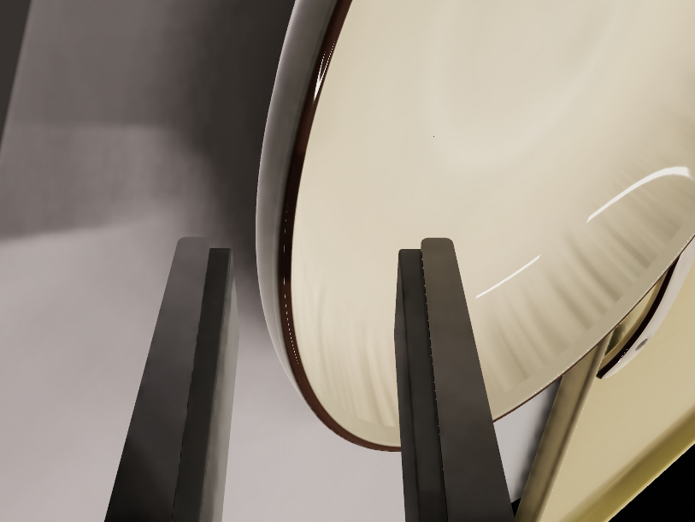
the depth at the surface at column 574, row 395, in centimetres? Around 34.1 cm.
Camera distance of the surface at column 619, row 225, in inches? It's 10.4 in away.
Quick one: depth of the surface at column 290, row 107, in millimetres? 131 mm or so.
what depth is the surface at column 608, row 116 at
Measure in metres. Estimated at 0.252 m.
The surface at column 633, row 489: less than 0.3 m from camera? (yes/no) no
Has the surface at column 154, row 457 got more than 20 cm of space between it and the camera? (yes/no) no
